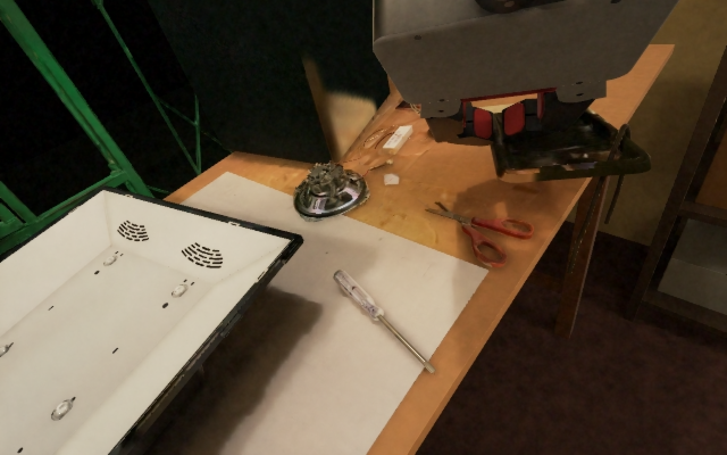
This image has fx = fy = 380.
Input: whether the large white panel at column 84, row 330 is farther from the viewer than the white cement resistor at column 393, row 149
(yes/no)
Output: no
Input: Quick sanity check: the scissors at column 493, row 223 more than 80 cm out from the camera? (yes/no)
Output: no
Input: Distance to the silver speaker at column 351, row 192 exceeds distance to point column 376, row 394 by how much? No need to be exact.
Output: approximately 23 cm
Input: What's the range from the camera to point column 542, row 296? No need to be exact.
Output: approximately 148 cm
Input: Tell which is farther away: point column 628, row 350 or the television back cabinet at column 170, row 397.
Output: point column 628, row 350
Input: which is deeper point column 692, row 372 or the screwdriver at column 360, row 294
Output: point column 692, row 372
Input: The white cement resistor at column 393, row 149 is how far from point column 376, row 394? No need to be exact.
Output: approximately 42 cm
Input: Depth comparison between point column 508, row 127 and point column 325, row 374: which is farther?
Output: point column 508, row 127
